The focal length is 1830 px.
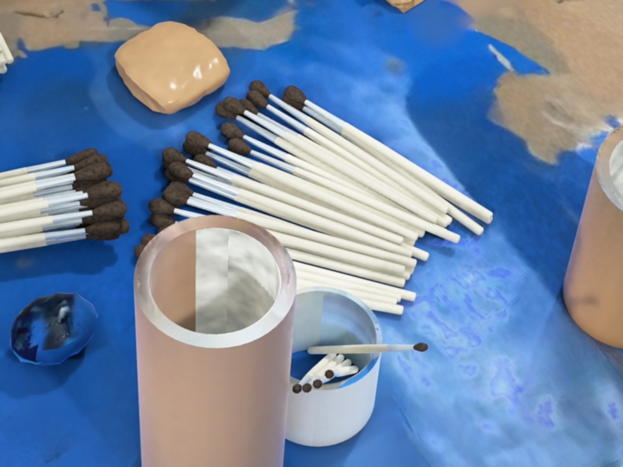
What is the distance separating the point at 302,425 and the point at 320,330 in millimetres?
79

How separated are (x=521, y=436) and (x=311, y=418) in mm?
152

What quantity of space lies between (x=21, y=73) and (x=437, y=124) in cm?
33.2

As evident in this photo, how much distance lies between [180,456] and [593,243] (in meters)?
0.326

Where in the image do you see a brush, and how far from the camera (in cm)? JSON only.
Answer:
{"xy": [166, 153], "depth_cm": 138.3}

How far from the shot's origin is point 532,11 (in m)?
1.517

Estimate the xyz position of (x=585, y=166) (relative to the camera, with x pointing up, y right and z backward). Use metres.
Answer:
(0.052, 0.212, -1.419)

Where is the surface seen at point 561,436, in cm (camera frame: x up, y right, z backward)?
(-14.1, 17.3, -127.0)

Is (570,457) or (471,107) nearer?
(570,457)

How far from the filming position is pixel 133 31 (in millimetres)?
1483

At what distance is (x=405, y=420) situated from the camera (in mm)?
1273

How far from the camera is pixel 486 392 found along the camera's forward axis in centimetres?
129.0

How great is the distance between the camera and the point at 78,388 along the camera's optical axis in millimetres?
1276

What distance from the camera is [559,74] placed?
147.6cm

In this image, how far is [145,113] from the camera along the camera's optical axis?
143.2cm

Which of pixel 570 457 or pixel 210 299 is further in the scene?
pixel 570 457

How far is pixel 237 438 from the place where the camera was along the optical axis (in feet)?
3.693

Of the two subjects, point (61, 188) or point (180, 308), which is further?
point (61, 188)
